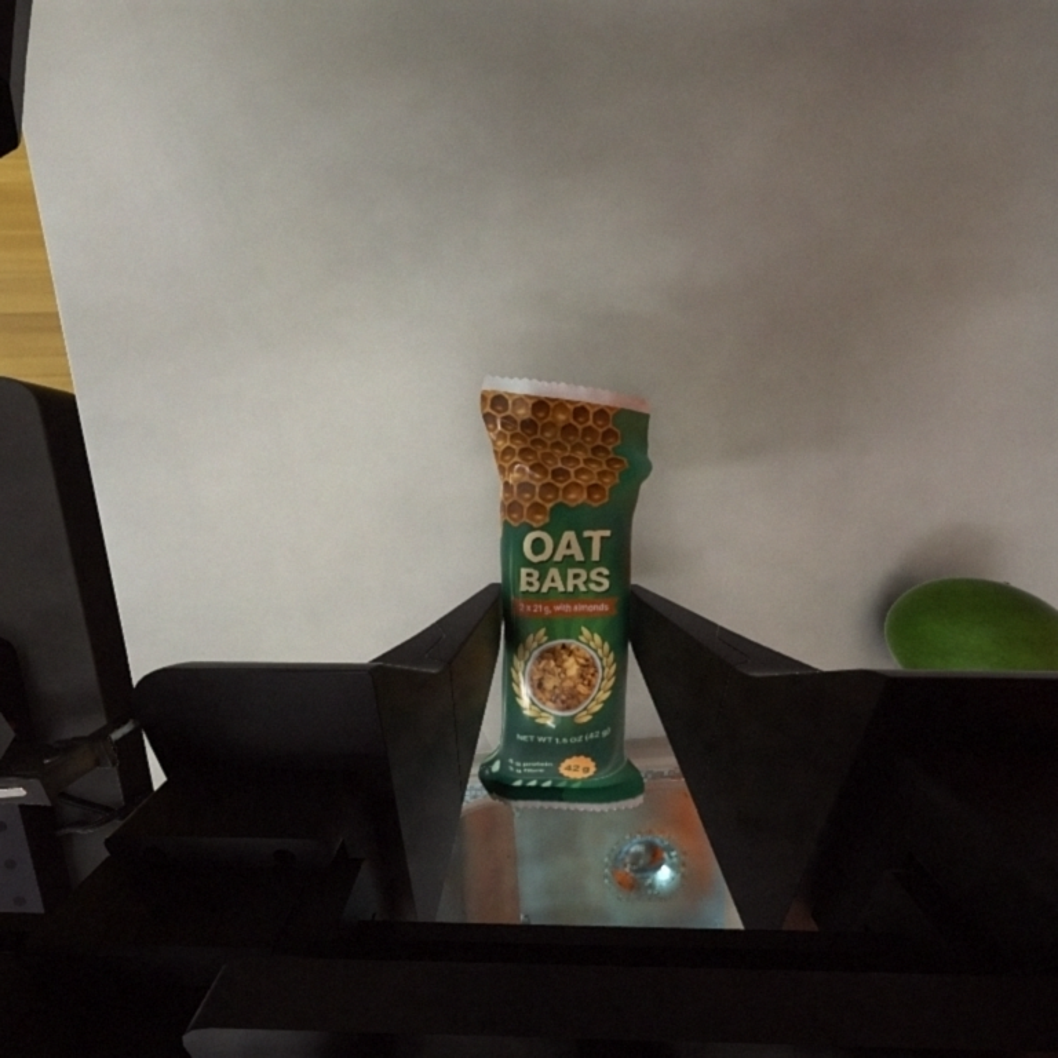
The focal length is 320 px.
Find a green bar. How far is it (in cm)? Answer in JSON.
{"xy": [564, 551], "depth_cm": 9.2}
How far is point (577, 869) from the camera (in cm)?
32.8
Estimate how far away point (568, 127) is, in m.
0.156
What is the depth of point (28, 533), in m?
0.189
